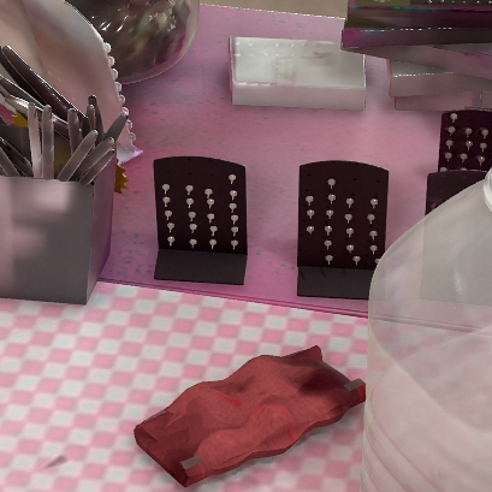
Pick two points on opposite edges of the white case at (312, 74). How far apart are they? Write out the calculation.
True size: about 9.8 cm
Edge pixels: (228, 70), (365, 77)
Apparent size = sqrt((365 - 228)^2 + (77 - 70)^2) = 137 px
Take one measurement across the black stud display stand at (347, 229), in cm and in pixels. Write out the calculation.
True size: about 5.7 cm
Edge pixels: (298, 229), (385, 230)
Apparent size = sqrt((385 - 298)^2 + (230 - 229)^2) = 87 px
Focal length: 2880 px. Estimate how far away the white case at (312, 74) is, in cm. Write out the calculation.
Depth = focal length * true size / apparent size = 2880 * 9.8 / 137 = 206.0 cm
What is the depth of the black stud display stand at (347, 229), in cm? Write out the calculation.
Depth = focal length * true size / apparent size = 2880 * 5.7 / 87 = 188.7 cm
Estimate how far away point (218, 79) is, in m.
2.092
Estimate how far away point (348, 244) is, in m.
1.893
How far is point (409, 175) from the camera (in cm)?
199.8
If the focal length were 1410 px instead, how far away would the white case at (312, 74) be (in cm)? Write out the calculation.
Depth = focal length * true size / apparent size = 1410 * 9.8 / 137 = 100.9 cm
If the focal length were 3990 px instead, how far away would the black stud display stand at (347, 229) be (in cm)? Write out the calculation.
Depth = focal length * true size / apparent size = 3990 * 5.7 / 87 = 261.4 cm
